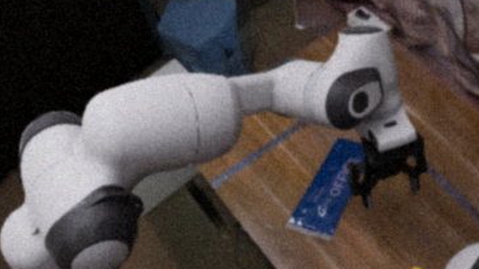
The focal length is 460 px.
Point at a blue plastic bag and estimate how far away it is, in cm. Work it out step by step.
Pixel: (331, 186)
Edge pixels: (312, 179), (350, 198)
Span in the image = sqrt((350 - 312)^2 + (198 - 179)^2) = 42 px
Actual span ≈ 11.0 cm
Distance = focal length * actual span / span in the image = 460 * 11.0 / 42 = 120.5 cm
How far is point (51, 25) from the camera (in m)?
2.025
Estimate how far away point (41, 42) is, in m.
2.074
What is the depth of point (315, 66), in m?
0.666
